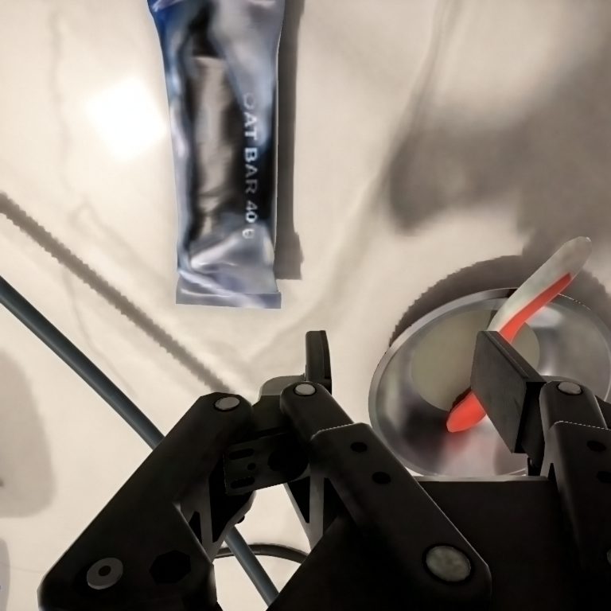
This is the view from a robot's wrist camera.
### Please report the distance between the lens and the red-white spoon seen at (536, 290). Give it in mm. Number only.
202

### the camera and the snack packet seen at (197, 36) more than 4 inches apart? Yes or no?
yes

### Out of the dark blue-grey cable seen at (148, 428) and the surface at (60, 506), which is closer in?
dark blue-grey cable seen at (148, 428)

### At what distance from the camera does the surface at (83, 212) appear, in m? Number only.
0.245

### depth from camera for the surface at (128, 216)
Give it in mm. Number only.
246

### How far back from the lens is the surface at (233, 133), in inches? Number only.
7.9

